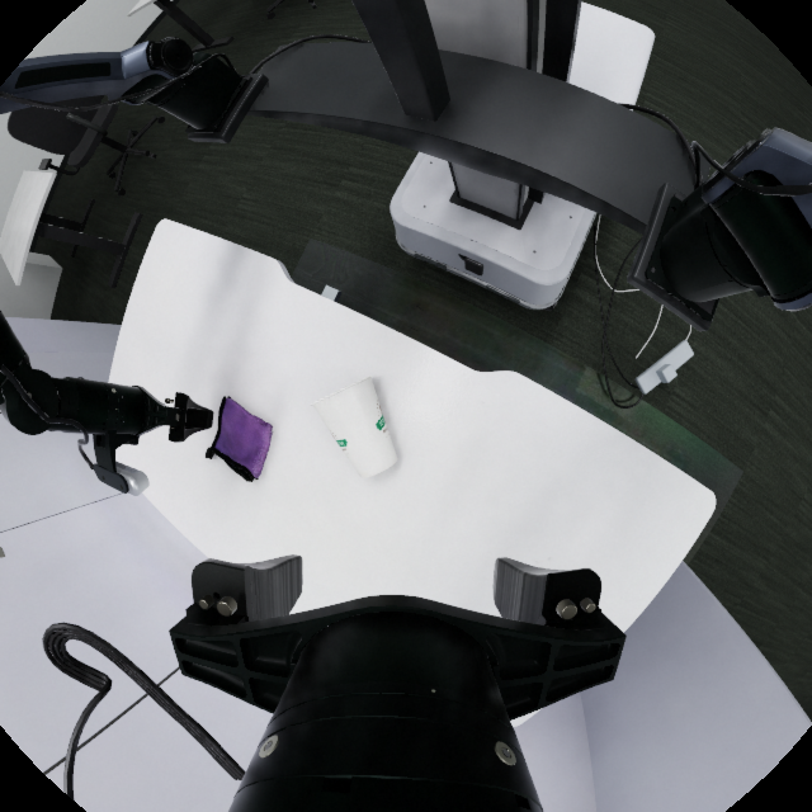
### find the forward offset of the white paper cup @ 354,415 from the fingertips along the approach axis
Answer in centimetres. Return JSON.
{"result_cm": 25.4}

### How far left/right, up/down and in/out from the fingertips is the surface at 433,140? Answer in centimetres. Return JSON. Use signs: + is right and up and forward.
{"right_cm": 3.3, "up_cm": 37.8, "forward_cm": 12.0}

### Are my fingertips within 69 cm of the surface at 308,509? Return JSON.
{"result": true}

### What's the lateral misalignment of the white paper cup @ 354,415 relative to the jaws? Answer in centimetres. Return JSON. Positive means right.
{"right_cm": -5.9}

